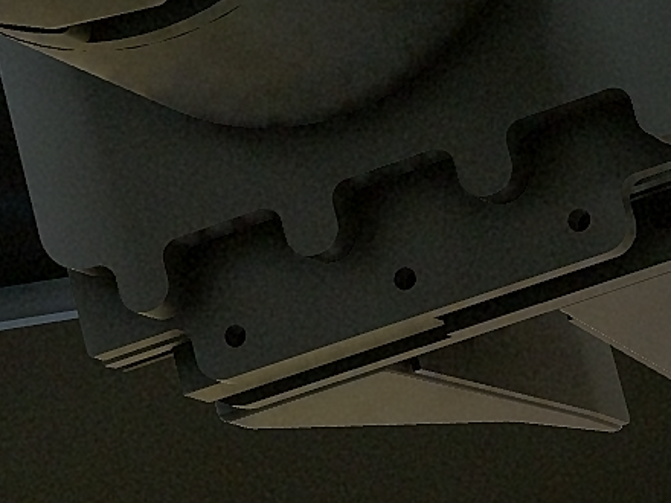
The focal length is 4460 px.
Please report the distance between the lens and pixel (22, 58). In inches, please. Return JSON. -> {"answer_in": 19.1}
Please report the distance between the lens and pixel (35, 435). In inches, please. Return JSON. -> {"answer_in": 27.5}
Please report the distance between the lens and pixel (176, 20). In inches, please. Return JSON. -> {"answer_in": 16.7}
